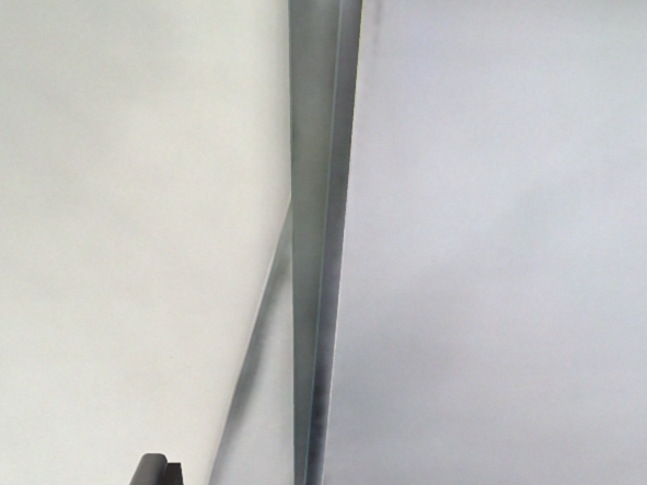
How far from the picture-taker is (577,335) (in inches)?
7.83

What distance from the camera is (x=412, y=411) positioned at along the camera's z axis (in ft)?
0.693

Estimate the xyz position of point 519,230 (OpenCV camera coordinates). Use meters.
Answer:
(0.040, -0.002, 0.188)

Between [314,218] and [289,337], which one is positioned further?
[289,337]

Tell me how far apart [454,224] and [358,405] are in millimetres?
51

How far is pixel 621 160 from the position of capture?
179 millimetres

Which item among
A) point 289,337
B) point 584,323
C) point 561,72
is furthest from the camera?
point 289,337

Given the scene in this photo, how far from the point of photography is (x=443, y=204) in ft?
0.609

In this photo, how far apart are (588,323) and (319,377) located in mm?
63

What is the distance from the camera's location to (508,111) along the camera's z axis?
0.176 meters

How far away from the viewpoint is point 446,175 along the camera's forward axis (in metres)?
0.183

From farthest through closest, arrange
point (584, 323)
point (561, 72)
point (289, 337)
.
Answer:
point (289, 337)
point (584, 323)
point (561, 72)

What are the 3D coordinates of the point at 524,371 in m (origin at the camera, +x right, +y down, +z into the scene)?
(0.045, 0.029, 0.204)

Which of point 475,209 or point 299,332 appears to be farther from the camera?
point 299,332

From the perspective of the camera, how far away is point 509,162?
0.181 metres

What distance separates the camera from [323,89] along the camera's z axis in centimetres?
18.4

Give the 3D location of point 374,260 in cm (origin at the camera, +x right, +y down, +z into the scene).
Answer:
(1.1, 0.4, 19.3)

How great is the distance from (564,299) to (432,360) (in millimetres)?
32

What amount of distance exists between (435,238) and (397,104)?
3.0 centimetres

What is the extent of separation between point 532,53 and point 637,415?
0.298 ft

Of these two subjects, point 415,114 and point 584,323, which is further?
point 584,323

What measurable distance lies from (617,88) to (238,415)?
0.400 feet

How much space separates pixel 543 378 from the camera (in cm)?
20.5
